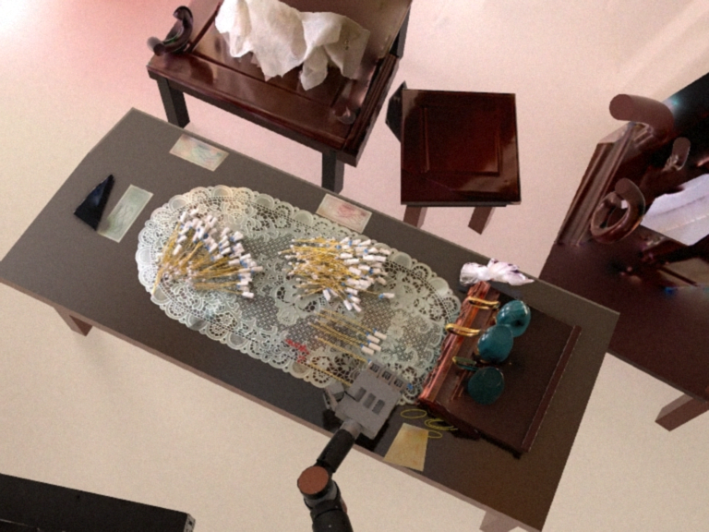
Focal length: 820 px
estimated depth of the dark teal cup near x=487, y=387: 1.8 metres
farther from lens, the crumpled white cloth near x=283, y=45 or the point at x=88, y=207: the crumpled white cloth near x=283, y=45
camera range to the black triangular wedge near x=86, y=212: 2.1 metres
lens-to-dark wooden side table near x=470, y=155 distance: 2.4 metres
the point at x=355, y=40 depth estimate: 2.4 metres
